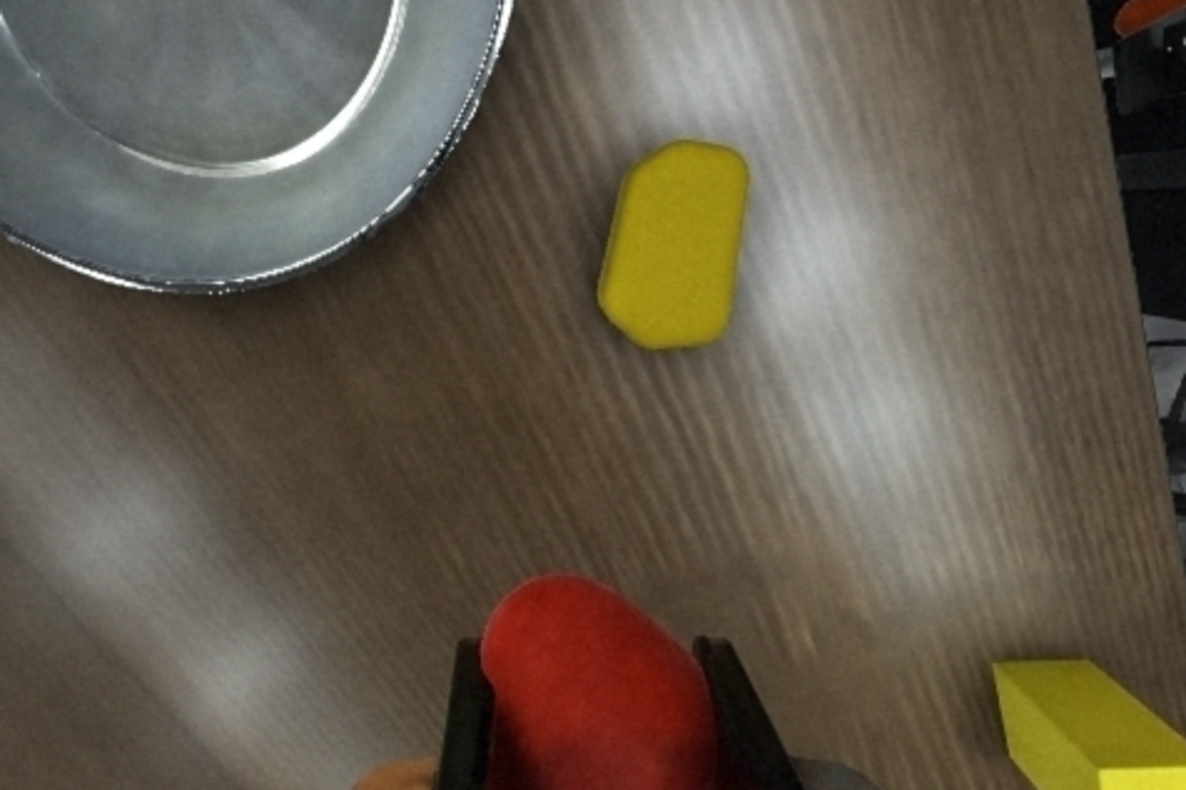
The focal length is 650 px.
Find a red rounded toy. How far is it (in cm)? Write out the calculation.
Location: (614, 741)
Endpoints: (496, 728), (712, 705)
Span in pixels = √((712 - 496)² + (728 - 705)²) = 217 px
Actual span ≈ 3.4 cm
Depth = focal length × actual span / span in pixels = 650 × 3.4 / 217 = 10.2 cm
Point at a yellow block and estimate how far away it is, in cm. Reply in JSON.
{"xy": [1137, 756], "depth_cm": 16.1}
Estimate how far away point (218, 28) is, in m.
0.14
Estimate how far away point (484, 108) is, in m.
0.15
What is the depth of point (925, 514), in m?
0.18
